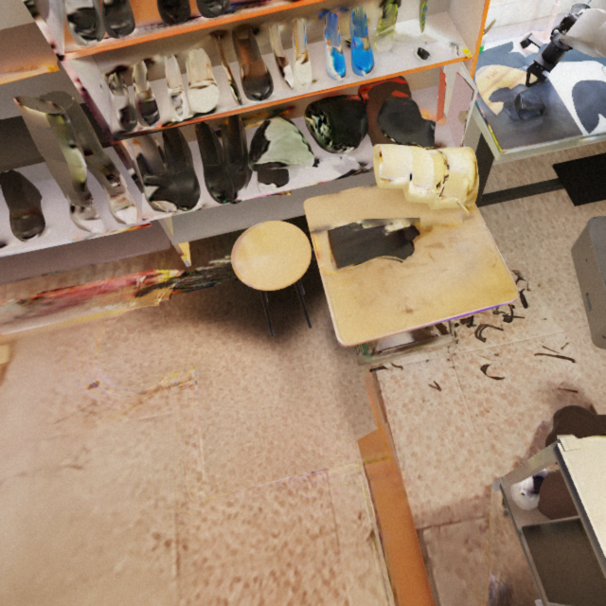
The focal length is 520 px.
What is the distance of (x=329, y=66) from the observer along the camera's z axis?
1.643 metres

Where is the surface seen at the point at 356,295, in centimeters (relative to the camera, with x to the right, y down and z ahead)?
(17.7, -2.3, 170.9)

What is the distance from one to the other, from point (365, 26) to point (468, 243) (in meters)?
0.784

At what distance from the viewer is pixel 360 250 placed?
178.4 centimetres

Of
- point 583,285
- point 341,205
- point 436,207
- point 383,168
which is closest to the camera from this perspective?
point 383,168

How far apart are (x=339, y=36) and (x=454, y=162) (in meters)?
0.547

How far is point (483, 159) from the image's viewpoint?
2048 mm

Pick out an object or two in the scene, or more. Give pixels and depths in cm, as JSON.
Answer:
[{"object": "wooden furniture", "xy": [363, 310], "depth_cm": 168.2}, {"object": "cream roll", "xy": [457, 177], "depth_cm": 169.7}, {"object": "black scrap", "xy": [395, 243], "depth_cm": 178.0}, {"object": "blue shoe", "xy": [332, 66], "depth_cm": 164.1}]

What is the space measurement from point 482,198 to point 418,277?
838 mm

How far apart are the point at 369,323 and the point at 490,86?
0.916m

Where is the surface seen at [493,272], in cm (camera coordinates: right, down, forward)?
(62.4, -10.1, 169.1)

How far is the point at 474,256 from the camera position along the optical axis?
68.01 inches

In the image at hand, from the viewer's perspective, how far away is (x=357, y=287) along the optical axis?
5.656 feet

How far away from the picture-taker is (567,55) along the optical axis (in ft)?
5.986

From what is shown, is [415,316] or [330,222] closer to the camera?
[415,316]

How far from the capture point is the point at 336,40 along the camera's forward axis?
168.0cm

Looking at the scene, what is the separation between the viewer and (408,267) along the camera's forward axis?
173.8 centimetres

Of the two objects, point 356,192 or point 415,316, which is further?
point 356,192
